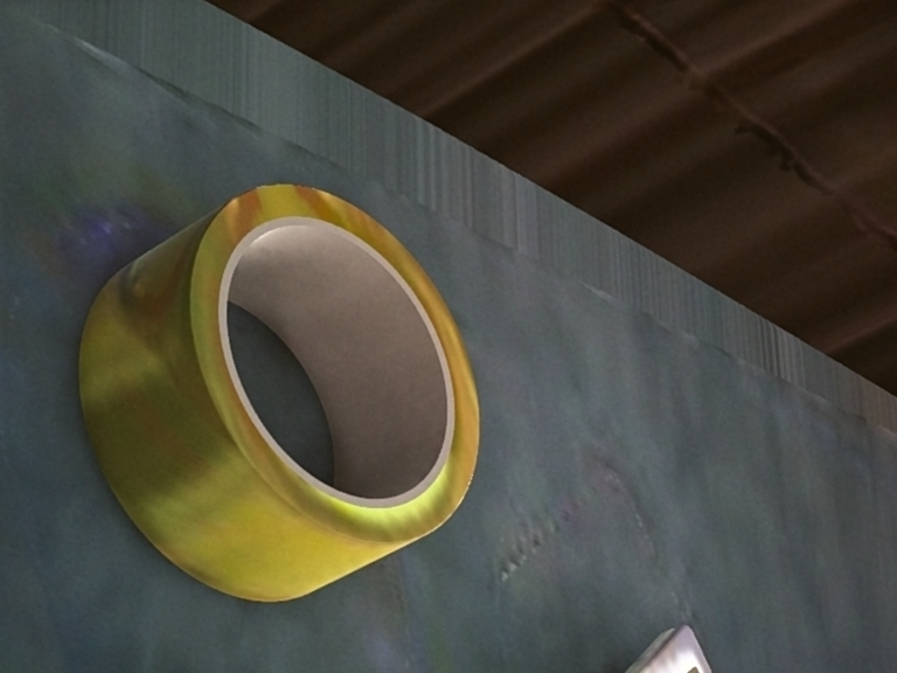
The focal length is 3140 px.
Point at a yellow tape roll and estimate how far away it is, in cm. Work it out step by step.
Location: (241, 480)
Edges: (192, 224), (363, 565)
Size in pixels = sqrt((363 - 192)^2 + (565 - 224)^2) = 381 px
Real size ≈ 11.5 cm
Depth = focal length * real size / size in pixels = 3140 * 11.5 / 381 = 94.8 cm
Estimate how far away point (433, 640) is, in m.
1.03
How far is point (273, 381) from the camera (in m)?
1.02
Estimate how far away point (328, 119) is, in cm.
109.1
